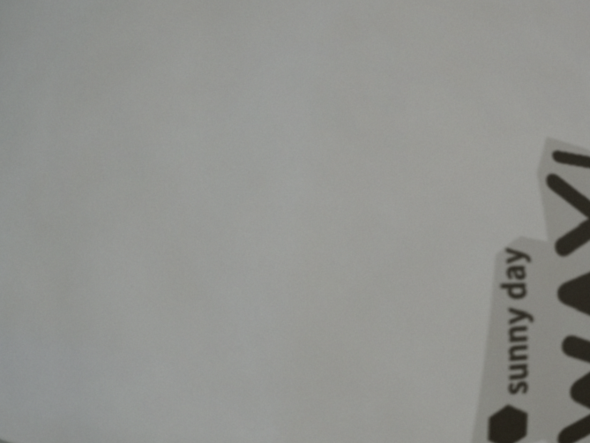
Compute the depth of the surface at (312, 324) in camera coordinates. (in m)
0.069
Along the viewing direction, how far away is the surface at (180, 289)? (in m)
0.074
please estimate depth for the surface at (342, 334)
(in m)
0.068
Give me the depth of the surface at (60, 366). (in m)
0.074
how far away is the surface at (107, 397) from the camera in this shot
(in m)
0.071
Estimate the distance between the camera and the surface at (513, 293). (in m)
0.065
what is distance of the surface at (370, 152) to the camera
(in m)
0.075
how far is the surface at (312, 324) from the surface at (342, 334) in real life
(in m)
0.005
